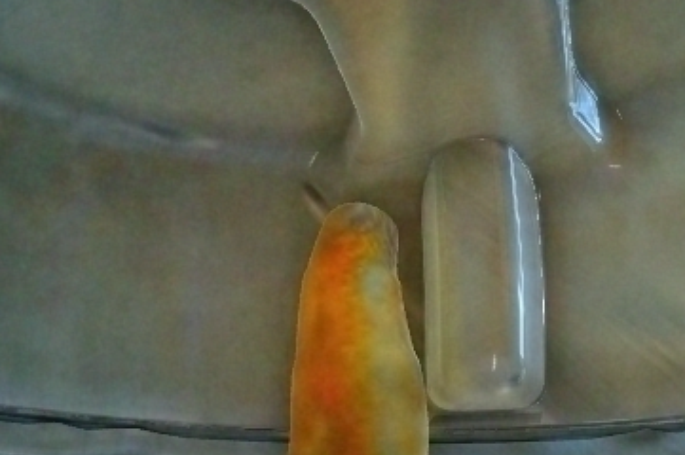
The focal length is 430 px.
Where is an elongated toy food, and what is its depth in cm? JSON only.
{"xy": [346, 382], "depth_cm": 8.6}
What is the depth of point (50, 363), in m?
0.086
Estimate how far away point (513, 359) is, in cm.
8.7
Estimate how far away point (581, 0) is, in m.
0.070
